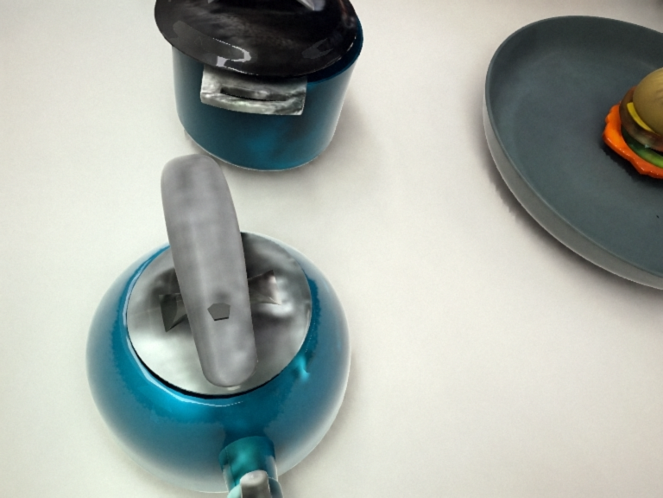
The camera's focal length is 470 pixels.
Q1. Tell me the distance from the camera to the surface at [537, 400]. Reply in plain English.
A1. Close to 26.2 centimetres.

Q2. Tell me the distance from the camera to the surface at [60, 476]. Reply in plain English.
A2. Close to 21.2 centimetres.

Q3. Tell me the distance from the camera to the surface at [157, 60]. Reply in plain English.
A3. Close to 34.7 centimetres.

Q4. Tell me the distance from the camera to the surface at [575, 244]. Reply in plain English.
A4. Close to 28.8 centimetres.

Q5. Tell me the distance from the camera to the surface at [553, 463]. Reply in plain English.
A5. Close to 24.6 centimetres.

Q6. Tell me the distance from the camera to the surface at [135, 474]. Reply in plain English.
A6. Close to 21.7 centimetres.

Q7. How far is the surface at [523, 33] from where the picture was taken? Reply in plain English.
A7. Roughly 36.9 centimetres.

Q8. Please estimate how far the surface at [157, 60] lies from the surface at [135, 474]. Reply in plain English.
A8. About 27.8 centimetres.

